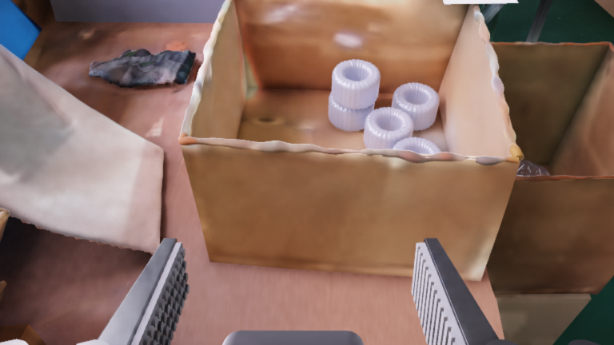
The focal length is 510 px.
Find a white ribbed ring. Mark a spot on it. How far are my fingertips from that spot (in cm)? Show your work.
Where the fingertips would meet: pixel (301, 247), depth ≈ 19.7 cm
White ribbed ring: pixel (364, 81), depth ≈ 67.1 cm
Ahead = object depth - fingertip depth = 67.1 - 19.7 = 47.4 cm
Right of the fingertips ≈ 7.9 cm
Down from the fingertips ≈ -14.9 cm
Total distance = √(ahead² + right² + down²) = √(47.4² + 7.9² + (-14.9)²) = 50.3 cm
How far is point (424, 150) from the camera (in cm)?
65.5
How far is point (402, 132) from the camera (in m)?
0.666
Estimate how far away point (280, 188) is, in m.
0.488
